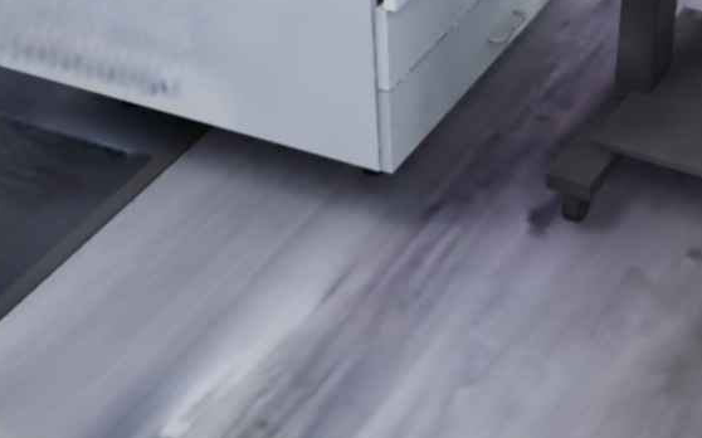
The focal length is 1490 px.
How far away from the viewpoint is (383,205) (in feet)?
7.638

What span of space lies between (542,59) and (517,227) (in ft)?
1.626

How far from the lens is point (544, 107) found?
2.530 meters

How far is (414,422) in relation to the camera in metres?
1.944

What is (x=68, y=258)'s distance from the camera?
2.259 meters

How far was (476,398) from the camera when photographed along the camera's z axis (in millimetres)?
1974

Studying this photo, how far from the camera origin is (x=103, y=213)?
2.340m

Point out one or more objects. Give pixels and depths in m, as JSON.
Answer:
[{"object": "drawer", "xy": [491, 18], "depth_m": 2.380}]

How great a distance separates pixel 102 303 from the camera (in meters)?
2.170

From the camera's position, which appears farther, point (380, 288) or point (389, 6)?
point (380, 288)

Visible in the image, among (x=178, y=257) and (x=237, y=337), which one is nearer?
(x=237, y=337)

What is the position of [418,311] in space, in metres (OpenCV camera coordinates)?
(0.096, 0.131, 2.121)

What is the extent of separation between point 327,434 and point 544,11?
115.6 cm

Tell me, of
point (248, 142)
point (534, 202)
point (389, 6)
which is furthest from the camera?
point (248, 142)

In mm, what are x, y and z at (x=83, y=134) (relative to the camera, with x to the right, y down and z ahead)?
(-452, -144, 2533)

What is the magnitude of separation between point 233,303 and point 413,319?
10.33 inches

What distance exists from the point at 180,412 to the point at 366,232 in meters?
0.453

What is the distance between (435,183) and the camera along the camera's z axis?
2370 millimetres
